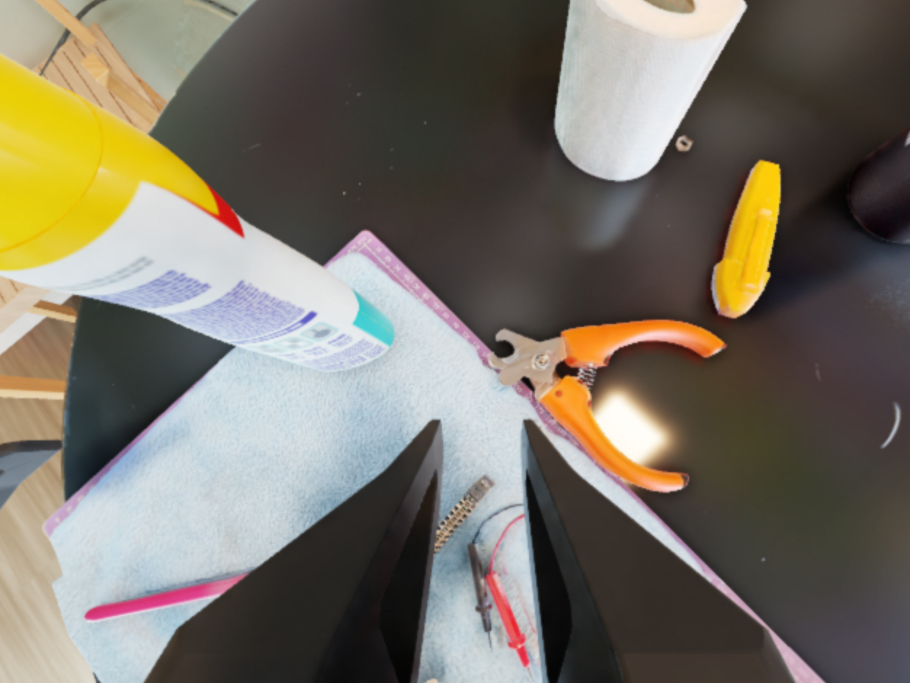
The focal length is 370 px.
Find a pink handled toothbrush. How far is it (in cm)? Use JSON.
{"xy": [98, 613], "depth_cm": 22.9}
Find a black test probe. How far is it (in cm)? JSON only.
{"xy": [481, 597], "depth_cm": 21.8}
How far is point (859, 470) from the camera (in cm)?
23.1
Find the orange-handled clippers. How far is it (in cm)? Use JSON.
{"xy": [579, 343], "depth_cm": 23.9}
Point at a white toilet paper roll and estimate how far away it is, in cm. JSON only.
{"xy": [635, 23], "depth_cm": 16.9}
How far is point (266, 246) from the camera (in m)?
0.130
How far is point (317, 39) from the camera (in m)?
0.299
